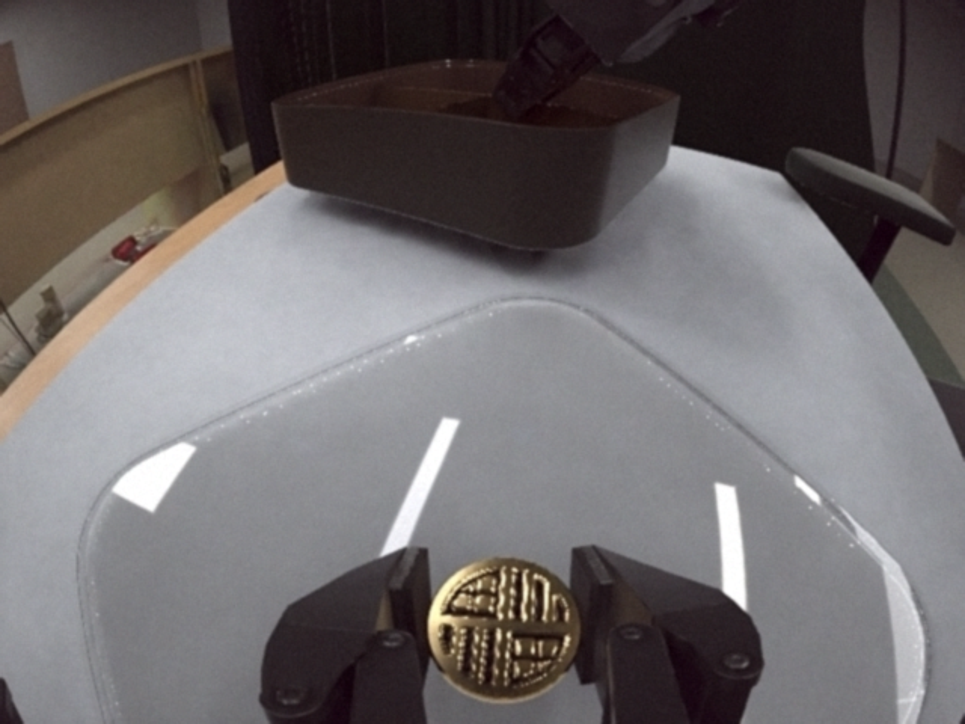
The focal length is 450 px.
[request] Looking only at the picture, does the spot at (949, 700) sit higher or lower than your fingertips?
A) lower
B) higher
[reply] A) lower
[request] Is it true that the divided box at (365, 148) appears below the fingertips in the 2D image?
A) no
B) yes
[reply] A) no
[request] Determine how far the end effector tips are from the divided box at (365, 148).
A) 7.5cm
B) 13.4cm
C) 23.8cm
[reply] C) 23.8cm
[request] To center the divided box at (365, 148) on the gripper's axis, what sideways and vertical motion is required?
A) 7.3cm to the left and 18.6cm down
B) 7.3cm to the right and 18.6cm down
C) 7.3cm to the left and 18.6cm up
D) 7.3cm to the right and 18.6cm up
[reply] C) 7.3cm to the left and 18.6cm up
